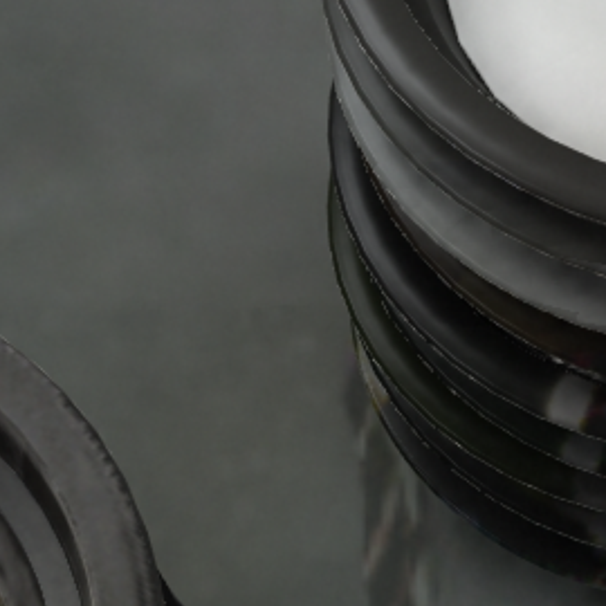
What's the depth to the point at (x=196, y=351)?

57 centimeters

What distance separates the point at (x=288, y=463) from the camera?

55 centimeters

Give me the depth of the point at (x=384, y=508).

55 centimeters

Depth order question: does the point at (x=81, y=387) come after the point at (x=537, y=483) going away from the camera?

Yes

